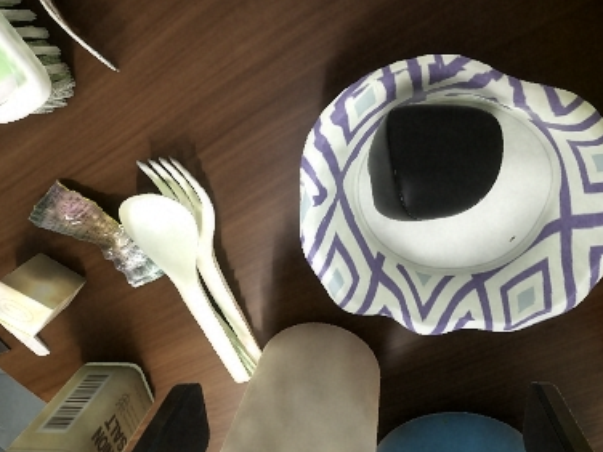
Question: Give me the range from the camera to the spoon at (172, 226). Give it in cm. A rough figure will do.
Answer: approximately 25 centimetres

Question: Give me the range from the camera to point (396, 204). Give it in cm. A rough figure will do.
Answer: approximately 16 centimetres

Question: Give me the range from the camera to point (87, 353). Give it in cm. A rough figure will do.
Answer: approximately 32 centimetres

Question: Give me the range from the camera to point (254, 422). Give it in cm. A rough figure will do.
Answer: approximately 20 centimetres

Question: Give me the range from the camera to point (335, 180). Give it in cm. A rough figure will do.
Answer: approximately 19 centimetres

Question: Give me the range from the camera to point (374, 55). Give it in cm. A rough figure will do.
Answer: approximately 18 centimetres

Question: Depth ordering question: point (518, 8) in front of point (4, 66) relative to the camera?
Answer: yes

